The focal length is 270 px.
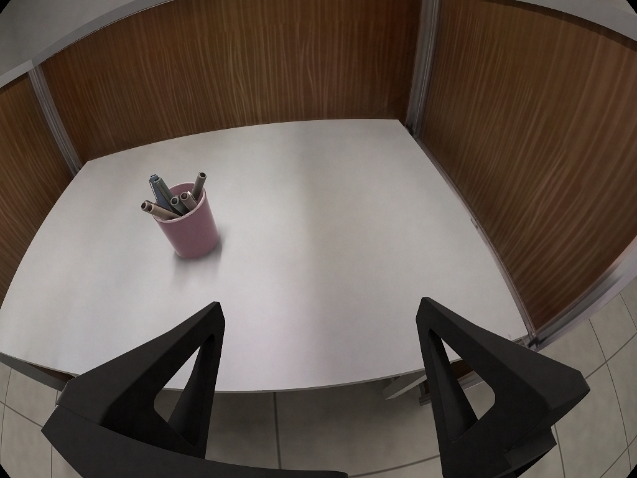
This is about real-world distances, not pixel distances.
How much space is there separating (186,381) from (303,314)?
7.22 inches

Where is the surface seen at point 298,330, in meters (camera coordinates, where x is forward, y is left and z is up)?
(0.336, 0.026, -0.120)

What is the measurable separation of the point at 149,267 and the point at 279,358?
10.96 inches

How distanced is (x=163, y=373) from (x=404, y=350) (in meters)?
0.313

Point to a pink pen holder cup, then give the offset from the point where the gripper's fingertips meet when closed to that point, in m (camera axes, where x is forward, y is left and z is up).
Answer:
(192, 243), offset (0.271, 0.196, 0.026)

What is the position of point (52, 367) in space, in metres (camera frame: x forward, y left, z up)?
(0.256, 0.451, -0.218)

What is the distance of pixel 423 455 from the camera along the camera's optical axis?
717mm

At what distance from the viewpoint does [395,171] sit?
568mm

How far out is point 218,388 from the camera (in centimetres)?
28.1

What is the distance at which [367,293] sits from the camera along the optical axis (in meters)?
0.372

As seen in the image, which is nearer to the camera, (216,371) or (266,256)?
(216,371)

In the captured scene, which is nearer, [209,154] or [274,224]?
[274,224]

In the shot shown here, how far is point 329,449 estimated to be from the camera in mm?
762

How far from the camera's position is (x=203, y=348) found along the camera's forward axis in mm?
99

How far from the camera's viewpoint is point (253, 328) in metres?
0.337

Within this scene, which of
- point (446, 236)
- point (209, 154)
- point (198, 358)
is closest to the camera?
point (198, 358)

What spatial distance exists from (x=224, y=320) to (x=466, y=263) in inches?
16.05

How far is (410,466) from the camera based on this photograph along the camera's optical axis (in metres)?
0.693
